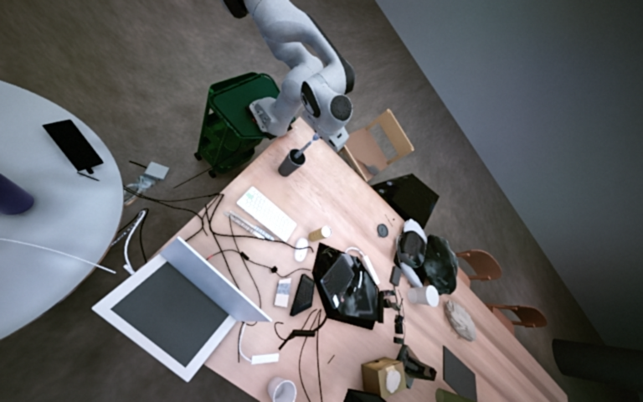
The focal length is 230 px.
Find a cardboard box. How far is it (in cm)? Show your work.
Pixel: (376, 372)
Edges: (362, 380), (404, 374)
Span in the image = √((404 − 362)² + (380 − 374)²) = 42 px
Actual span ≈ 19.2 cm
Distance from the camera = focal length × actual span ÷ span in the image = 230 × 19.2 ÷ 42 = 105.1 cm
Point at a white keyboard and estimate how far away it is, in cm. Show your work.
Pixel: (275, 221)
Edges: (244, 195), (290, 234)
Span in the image = √((290 − 244)² + (234 − 195)²) = 60 px
Actual span ≈ 27.2 cm
Distance from the camera = focal length × actual span ÷ span in the image = 230 × 27.2 ÷ 60 = 104.3 cm
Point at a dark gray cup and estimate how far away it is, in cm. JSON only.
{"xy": [283, 171], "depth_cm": 109.8}
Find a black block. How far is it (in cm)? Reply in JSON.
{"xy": [299, 304], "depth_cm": 96.1}
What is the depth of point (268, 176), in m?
1.10
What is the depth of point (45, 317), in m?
1.08
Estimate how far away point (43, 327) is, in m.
1.06
